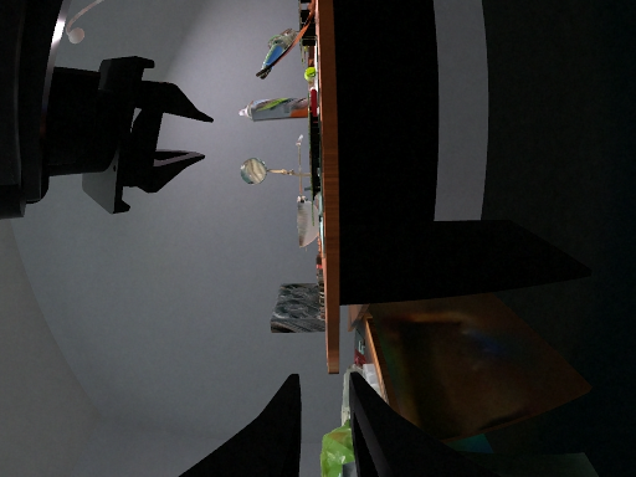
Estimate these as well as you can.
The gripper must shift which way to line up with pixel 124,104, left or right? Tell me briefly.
Hmm, left.
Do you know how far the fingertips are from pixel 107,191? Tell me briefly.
Roughly 17.6cm.
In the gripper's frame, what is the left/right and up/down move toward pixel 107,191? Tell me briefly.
The gripper should go 14.0cm to the left and 6.4cm up.
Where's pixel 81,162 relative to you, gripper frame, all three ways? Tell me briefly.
14.2cm to the left, 8.6cm up and 6.1cm forward, gripper frame.
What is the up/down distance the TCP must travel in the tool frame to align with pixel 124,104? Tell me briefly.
I'd say 11.8cm up.
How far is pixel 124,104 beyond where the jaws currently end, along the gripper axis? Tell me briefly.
7.9cm in the pointing direction.
